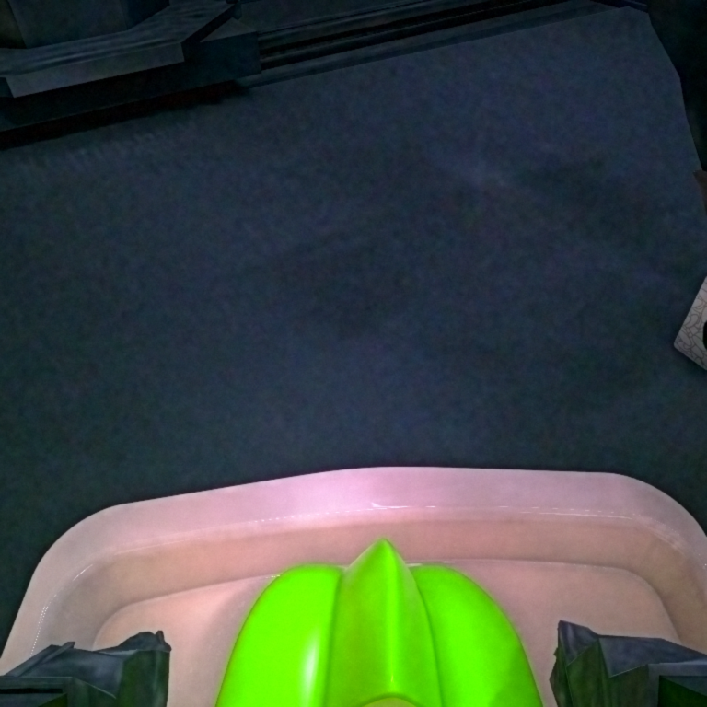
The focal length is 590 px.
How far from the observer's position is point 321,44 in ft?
1.346

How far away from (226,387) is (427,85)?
268mm

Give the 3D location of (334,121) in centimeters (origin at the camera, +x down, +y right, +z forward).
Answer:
(-13.0, -1.1, 32.9)

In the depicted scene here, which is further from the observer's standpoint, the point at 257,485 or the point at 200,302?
the point at 200,302

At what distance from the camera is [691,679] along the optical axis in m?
0.067

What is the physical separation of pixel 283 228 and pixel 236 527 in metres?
0.148

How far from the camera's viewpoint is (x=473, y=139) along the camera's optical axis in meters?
0.309

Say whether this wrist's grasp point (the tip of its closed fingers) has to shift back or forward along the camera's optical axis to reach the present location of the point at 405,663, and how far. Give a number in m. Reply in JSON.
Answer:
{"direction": "back", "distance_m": 0.019}

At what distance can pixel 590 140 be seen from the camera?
0.305 meters

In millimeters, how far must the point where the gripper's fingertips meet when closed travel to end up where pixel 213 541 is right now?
49

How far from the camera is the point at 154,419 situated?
17.5cm

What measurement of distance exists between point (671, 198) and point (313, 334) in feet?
0.583

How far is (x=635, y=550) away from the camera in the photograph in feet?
0.443

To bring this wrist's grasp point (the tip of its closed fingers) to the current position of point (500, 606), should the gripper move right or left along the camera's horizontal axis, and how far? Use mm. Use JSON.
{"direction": "right", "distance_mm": 31}

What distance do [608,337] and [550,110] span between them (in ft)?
0.633

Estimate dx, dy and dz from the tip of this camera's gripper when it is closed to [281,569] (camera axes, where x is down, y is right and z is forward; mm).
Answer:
(0, -18, 38)

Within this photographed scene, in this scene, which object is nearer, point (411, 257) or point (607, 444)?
point (607, 444)

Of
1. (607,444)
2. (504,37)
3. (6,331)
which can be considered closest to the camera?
(607,444)

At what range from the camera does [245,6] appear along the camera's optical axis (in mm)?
510

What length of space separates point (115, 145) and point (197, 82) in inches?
2.41

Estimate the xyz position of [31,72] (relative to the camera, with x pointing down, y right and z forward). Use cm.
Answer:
(-13.2, -15.1, 27.6)

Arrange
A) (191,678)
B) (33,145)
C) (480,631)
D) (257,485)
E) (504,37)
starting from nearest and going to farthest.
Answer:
(480,631)
(191,678)
(257,485)
(33,145)
(504,37)

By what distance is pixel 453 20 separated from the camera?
1.481 feet

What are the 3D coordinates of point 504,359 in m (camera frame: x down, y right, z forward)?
(0.002, 0.049, 0.191)

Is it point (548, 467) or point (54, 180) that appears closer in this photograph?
point (548, 467)

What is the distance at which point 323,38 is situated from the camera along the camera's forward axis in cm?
40.9
